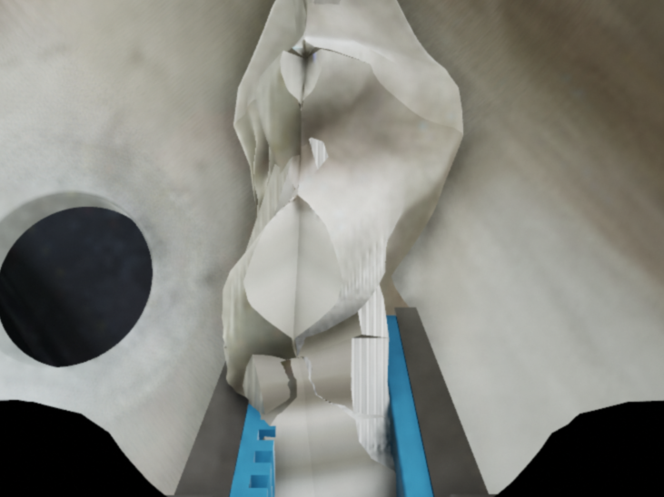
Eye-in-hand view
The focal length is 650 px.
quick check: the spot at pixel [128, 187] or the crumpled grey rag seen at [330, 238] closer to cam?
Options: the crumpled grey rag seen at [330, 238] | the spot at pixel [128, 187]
the crumpled grey rag seen at [330, 238]
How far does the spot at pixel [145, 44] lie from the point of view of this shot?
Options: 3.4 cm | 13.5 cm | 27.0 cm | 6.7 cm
13.5 cm
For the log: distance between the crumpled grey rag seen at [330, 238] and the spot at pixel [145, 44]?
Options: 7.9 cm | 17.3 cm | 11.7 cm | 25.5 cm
7.9 cm
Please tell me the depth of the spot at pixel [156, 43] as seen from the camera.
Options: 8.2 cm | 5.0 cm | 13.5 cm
13.5 cm
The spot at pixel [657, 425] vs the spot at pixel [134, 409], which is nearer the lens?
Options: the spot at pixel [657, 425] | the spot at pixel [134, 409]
the spot at pixel [657, 425]
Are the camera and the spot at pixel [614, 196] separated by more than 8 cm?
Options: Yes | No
Yes
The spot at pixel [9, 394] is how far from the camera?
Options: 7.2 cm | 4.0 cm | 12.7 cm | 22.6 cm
12.7 cm
